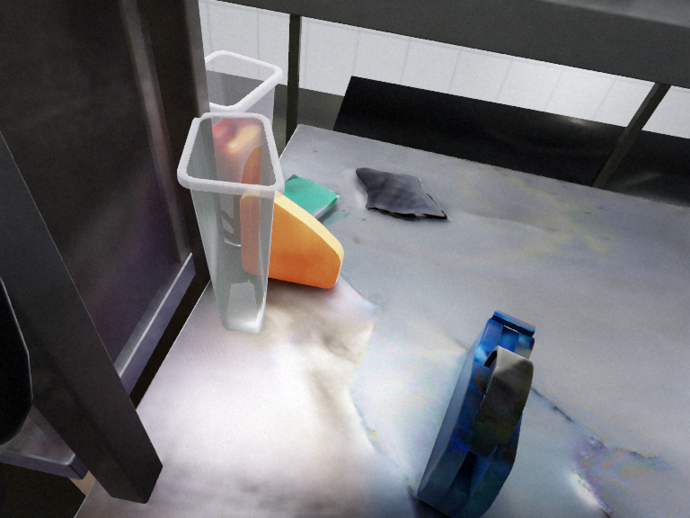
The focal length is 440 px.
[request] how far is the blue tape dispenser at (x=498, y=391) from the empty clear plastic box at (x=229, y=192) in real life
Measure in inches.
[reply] 11.3in.
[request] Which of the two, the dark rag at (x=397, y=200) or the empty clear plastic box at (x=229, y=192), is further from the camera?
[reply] The dark rag.
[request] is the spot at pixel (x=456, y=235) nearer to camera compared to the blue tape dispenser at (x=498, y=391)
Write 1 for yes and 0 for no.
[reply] 0
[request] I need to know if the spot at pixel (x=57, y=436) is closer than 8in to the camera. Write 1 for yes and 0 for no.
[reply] 0
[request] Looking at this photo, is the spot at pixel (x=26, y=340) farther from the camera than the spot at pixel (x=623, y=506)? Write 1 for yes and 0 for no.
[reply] 0
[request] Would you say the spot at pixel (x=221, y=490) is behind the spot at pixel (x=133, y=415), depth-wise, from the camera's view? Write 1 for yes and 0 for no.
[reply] 1
